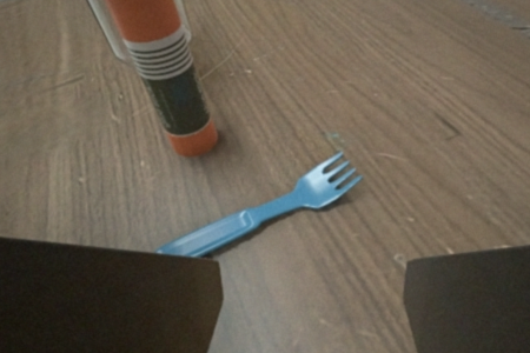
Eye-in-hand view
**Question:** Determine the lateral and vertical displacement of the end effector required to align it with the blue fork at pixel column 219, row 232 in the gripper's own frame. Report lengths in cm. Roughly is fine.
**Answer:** Left 5 centimetres, then down 4 centimetres.

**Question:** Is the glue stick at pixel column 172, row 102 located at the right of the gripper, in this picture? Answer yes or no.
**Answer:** No.

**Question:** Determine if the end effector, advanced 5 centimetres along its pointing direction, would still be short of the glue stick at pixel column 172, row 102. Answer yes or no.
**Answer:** Yes.

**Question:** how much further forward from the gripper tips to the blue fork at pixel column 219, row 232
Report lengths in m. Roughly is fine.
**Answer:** 0.08 metres.

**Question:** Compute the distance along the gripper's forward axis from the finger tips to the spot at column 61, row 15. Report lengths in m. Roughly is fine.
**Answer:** 0.30 metres.

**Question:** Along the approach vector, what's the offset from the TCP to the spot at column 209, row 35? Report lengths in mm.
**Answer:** 256 millimetres.

